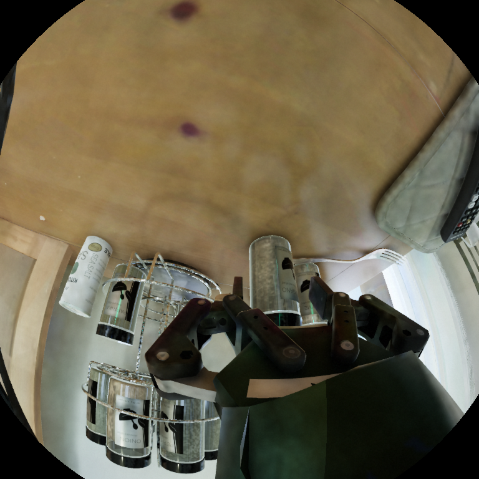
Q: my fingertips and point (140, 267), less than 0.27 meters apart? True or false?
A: True
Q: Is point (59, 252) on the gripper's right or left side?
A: Left
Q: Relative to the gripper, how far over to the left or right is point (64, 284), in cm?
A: Left 36.3 centimeters
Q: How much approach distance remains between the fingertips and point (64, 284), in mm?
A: Roughly 83 millimeters
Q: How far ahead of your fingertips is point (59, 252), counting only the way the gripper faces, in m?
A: Roughly 0.031 meters
